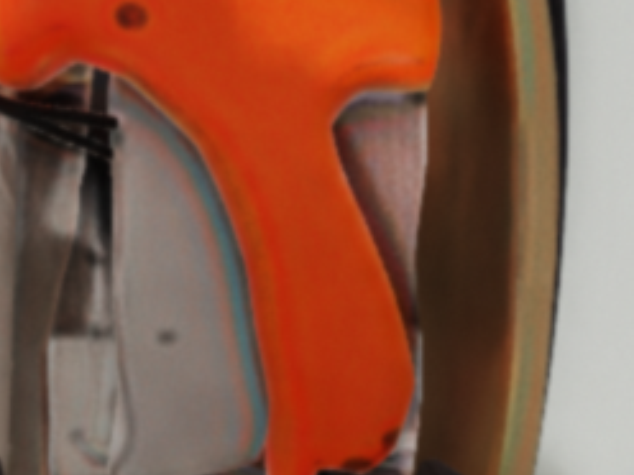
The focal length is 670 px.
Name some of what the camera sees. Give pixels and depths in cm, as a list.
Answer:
- orange tagging gun (231, 302): 13.1 cm

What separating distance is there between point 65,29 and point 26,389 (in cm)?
7.8

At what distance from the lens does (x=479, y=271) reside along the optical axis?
138mm

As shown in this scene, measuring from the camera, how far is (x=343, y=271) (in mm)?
129

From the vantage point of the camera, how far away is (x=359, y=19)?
4.93 inches

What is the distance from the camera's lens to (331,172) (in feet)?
0.42

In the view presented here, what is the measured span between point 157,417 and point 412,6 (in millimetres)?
96

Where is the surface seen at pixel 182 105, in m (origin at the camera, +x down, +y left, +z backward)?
(-0.024, 0.024, -0.117)

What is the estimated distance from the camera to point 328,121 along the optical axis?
0.13m

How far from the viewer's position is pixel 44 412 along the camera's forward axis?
13.5 centimetres

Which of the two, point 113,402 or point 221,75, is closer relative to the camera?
point 221,75

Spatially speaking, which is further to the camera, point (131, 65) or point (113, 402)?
point (113, 402)

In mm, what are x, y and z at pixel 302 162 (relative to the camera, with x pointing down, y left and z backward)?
(-14, 3, -124)

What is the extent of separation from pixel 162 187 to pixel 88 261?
29 mm

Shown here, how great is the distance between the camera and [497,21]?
124 mm

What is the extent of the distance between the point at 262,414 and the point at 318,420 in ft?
0.04

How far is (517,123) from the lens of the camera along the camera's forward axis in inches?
4.73
